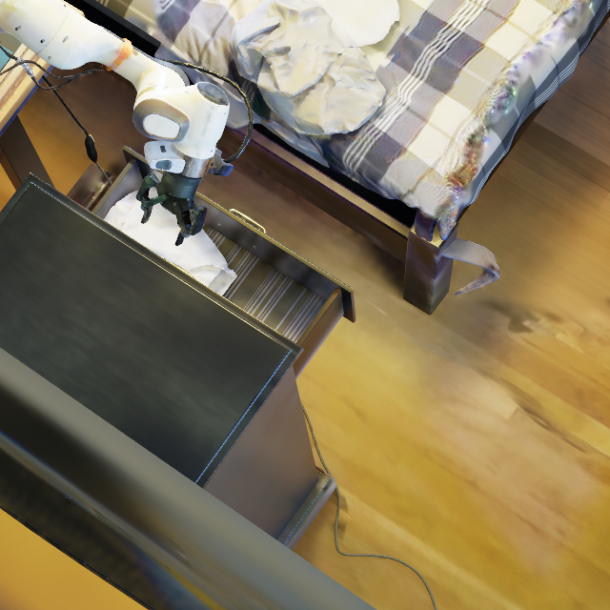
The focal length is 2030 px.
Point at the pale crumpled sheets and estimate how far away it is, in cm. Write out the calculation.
Pixel: (313, 55)
Opposite edges: (236, 67), (372, 67)
Apparent size = 372 - 236 = 136 px
Real size: about 31.5 cm
Distance from the camera = focal length * real size / apparent size = 2030 * 31.5 / 136 = 470.2 cm
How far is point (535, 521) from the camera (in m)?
4.958
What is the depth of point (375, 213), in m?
4.824
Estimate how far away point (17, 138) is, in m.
4.821
